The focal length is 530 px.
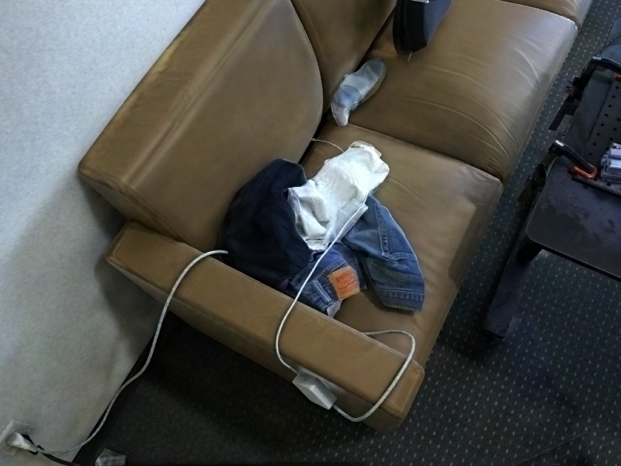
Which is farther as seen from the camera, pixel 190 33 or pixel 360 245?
pixel 360 245

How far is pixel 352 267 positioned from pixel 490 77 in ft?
2.300

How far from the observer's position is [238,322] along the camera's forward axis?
103.7cm

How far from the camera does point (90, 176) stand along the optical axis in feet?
3.302

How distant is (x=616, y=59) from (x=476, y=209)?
44.6 cm

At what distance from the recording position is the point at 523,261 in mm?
1687

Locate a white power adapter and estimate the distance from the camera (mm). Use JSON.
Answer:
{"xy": [327, 400], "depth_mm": 1058}

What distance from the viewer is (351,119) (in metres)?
1.534

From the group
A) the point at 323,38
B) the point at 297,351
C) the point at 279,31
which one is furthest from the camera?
the point at 323,38

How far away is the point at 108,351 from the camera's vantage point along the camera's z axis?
4.727 ft

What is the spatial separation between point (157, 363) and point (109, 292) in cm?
48.7

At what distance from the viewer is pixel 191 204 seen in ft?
3.588

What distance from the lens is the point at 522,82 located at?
57.86 inches

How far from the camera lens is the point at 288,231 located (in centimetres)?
111.7

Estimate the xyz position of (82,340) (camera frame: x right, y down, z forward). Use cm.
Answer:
(-56.0, 26.3, 130.4)

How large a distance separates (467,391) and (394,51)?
1.055m

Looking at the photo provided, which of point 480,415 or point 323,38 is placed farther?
point 480,415

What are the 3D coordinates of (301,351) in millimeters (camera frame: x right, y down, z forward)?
(-17, 224, 1005)

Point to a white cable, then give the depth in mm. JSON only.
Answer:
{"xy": [191, 264], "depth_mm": 1073}
